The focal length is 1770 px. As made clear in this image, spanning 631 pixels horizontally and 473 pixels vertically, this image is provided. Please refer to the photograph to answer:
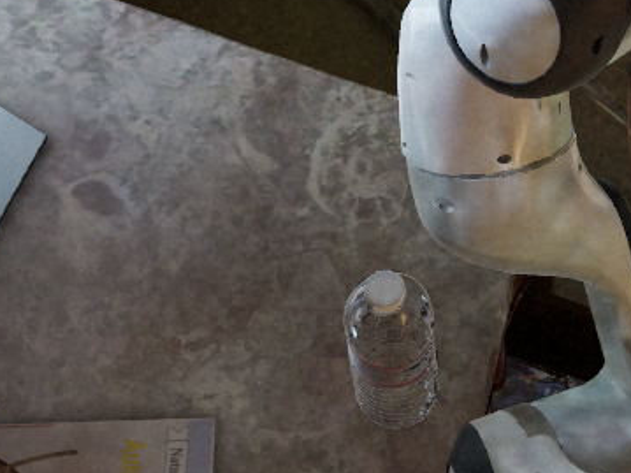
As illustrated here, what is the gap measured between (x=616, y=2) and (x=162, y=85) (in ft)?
2.13

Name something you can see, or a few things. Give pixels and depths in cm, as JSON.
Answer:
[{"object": "clear water bottle", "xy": [398, 352], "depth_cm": 122.8}]

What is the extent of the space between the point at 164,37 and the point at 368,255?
0.28m

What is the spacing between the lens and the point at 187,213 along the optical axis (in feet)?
4.82

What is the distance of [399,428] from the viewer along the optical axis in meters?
1.37

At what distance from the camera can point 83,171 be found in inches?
58.83

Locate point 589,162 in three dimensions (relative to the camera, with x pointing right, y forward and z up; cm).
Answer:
(32.3, 207.8, 8.7)

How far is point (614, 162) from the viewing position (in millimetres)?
2076

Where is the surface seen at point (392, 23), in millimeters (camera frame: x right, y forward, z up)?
(94, 2156, 258)

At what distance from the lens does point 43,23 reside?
1564mm

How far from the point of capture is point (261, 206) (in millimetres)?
1466

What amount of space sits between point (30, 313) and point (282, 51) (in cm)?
81.7

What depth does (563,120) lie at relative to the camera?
1.10 m

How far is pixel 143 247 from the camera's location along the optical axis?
1.46 m
